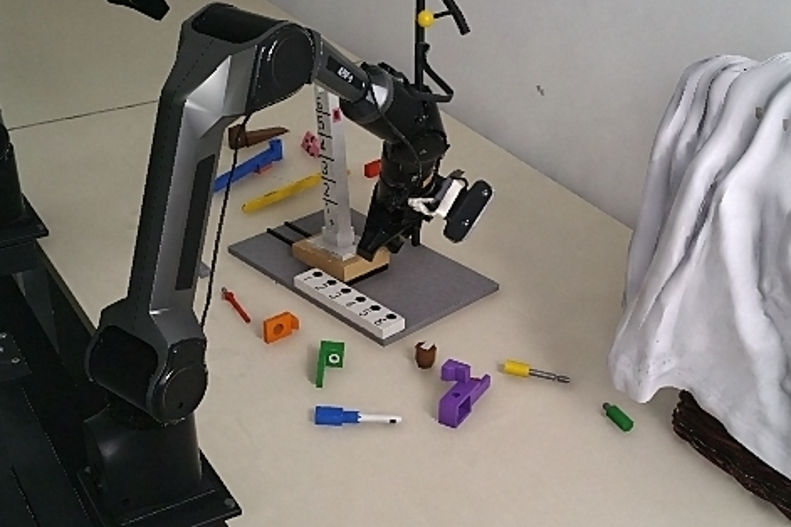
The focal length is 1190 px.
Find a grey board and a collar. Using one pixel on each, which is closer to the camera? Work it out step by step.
Grey board: pixel (392, 302), depth ≈ 139.6 cm
Collar: pixel (469, 388), depth ≈ 121.6 cm
Compare the depths: 121.6 < 139.6
Closer: collar
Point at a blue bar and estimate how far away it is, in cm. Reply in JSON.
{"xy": [276, 146], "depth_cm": 174.4}
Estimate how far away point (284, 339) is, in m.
1.34
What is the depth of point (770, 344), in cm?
103.6
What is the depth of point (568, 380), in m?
1.27
